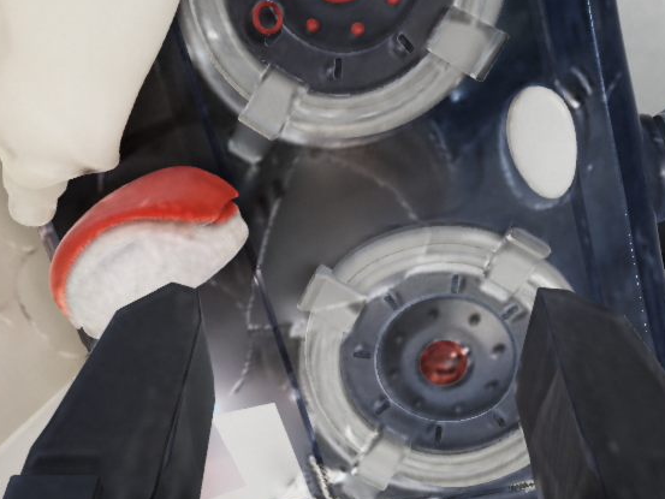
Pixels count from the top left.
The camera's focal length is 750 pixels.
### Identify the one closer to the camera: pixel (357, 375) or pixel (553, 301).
Pixel (553, 301)

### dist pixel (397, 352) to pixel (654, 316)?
71 millimetres

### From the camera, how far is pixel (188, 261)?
194 millimetres

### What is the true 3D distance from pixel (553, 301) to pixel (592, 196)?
96 millimetres

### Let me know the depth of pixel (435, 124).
197 millimetres

